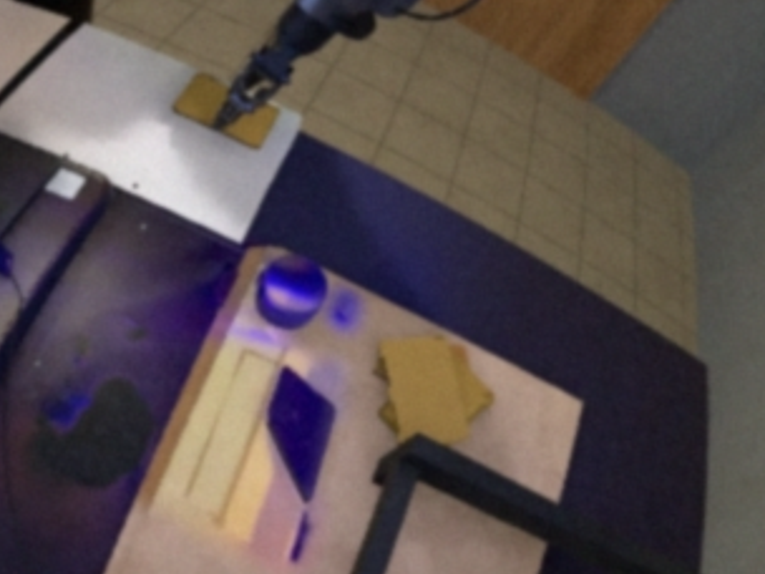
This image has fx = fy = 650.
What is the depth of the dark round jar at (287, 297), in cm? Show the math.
Physical size ≈ 6.6 cm
Edges: (274, 325), (307, 259)
Size in pixels = √((307 − 274)² + (325 − 259)²) = 74 px
Depth = focal length × physical size ÷ size in pixels = 650 × 6.6 ÷ 74 = 58.0 cm
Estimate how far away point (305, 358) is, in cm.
58.3
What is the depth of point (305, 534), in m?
0.513
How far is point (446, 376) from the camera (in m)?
0.600
